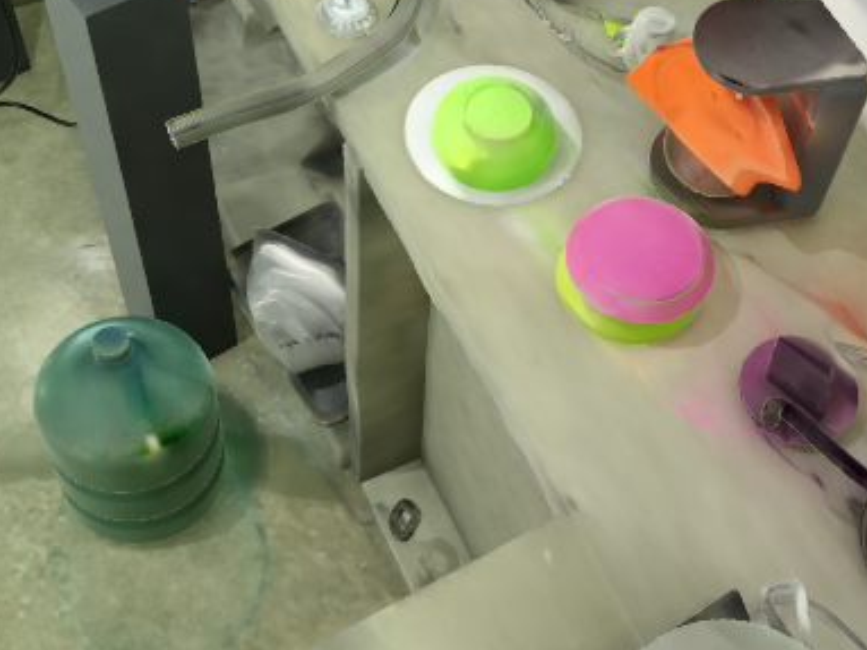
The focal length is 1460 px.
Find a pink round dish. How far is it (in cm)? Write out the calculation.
Pixel: (637, 261)
Edges: (565, 260), (714, 260)
Apparent size = 714 - 565 = 149 px
True size ≈ 17.6 cm
Distance from the camera = focal length × true size / apparent size = 1460 × 17.6 / 149 = 172.5 cm
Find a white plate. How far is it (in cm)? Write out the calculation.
Pixel: (567, 118)
Edges: (402, 135), (581, 135)
Apparent size = 581 - 402 = 179 px
True size ≈ 22.6 cm
Distance from the camera = focal length × true size / apparent size = 1460 × 22.6 / 179 = 184.3 cm
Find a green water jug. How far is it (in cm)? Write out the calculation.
Pixel: (150, 481)
Edges: (49, 457), (216, 401)
Apparent size = √((216 - 49)² + (457 - 401)²) = 176 px
True size ≈ 26.0 cm
Distance from the camera = focal length × true size / apparent size = 1460 × 26.0 / 176 = 215.7 cm
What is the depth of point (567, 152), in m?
1.846
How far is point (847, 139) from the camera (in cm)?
172.1
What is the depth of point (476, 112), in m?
1.776
